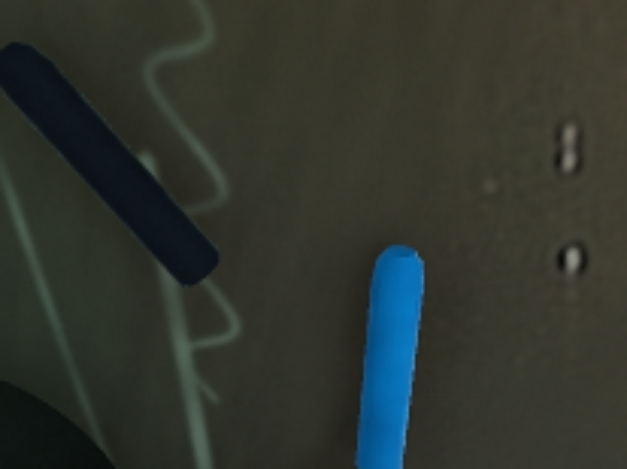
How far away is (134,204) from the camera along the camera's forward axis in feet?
0.307

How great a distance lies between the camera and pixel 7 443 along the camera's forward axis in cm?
10.2

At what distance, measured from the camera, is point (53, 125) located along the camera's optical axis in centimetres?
9.0

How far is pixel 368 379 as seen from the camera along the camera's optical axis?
0.336 ft

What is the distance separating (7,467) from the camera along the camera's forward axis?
101 mm

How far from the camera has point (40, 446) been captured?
4.14 inches

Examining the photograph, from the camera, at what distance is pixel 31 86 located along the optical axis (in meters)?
0.089

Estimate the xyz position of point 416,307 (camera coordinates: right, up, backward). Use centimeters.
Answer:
(1.3, -1.0, -9.8)

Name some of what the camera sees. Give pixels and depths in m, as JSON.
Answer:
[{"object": "dark crayon", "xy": [116, 170], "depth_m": 0.092}]

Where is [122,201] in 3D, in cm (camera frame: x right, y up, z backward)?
(-2.2, 0.4, -9.3)

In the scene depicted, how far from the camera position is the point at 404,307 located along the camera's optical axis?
3.81 inches
